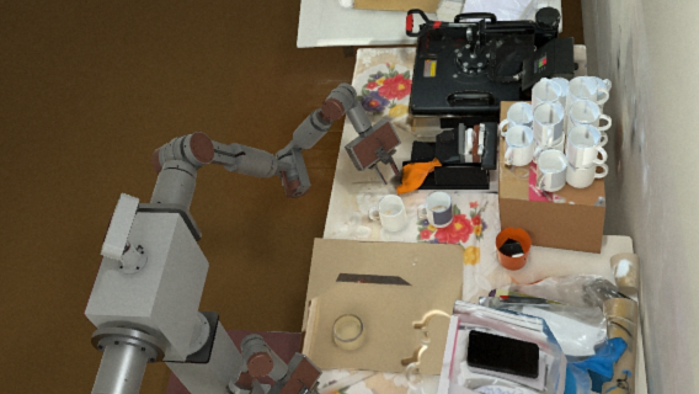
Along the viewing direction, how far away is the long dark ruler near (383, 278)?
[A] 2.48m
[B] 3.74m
[A] 2.48m
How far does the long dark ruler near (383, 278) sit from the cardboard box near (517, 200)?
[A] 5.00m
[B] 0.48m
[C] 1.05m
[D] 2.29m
[B] 0.48m
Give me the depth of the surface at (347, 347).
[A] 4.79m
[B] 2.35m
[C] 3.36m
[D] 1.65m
[B] 2.35m
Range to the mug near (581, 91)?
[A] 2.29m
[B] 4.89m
[A] 2.29m
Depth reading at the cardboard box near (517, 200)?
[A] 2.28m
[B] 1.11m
[A] 2.28m
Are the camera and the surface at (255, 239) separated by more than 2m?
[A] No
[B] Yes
[B] Yes
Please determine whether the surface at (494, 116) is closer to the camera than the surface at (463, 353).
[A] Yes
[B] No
[B] No
